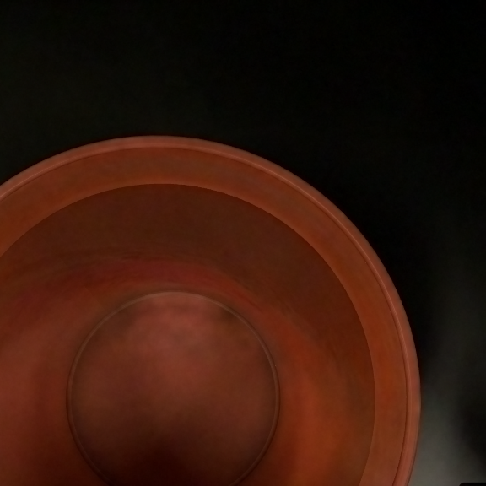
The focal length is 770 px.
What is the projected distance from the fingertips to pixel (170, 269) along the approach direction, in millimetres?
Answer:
57mm
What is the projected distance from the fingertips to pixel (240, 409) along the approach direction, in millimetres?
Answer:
40mm
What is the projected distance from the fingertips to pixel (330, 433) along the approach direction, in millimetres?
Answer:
14mm
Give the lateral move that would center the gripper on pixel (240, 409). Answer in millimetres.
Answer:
Right by 17mm
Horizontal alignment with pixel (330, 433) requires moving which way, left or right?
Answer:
Right
